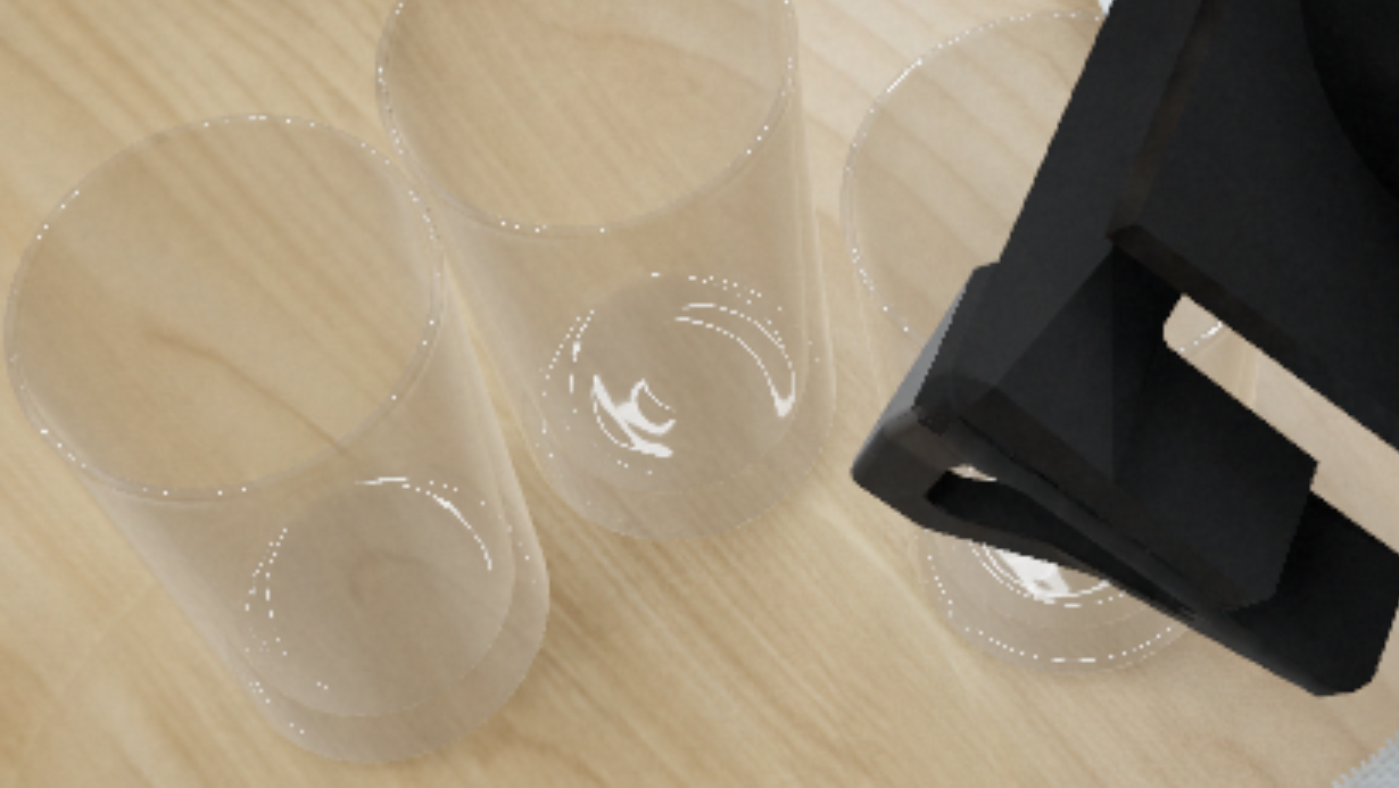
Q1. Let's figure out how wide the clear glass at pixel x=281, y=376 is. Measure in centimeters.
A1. 6.0

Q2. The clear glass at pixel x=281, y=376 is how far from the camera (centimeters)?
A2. 46.9

